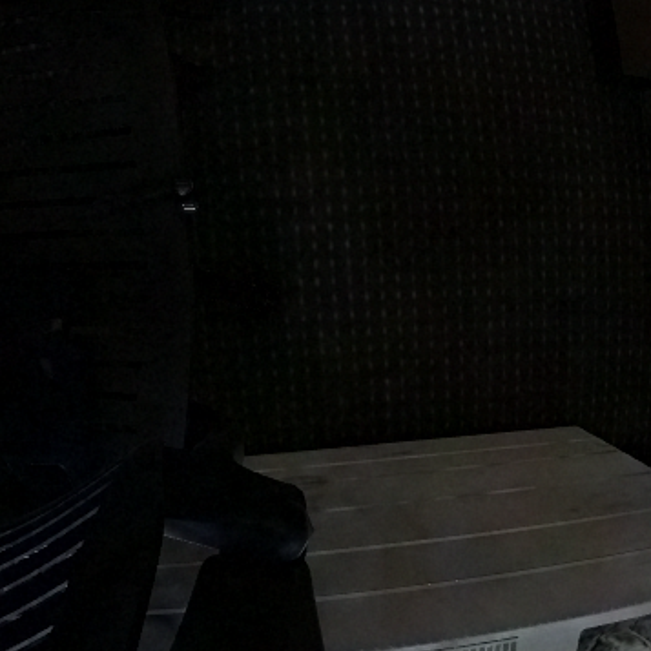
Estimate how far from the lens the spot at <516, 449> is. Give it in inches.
29.5 in

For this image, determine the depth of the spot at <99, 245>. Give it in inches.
17.7 in

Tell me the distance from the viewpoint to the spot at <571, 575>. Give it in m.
0.431 m

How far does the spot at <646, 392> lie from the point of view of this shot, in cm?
97.4 cm

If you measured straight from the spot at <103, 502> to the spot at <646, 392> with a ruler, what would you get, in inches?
38.1 in

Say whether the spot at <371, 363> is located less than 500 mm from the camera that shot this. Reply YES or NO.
NO

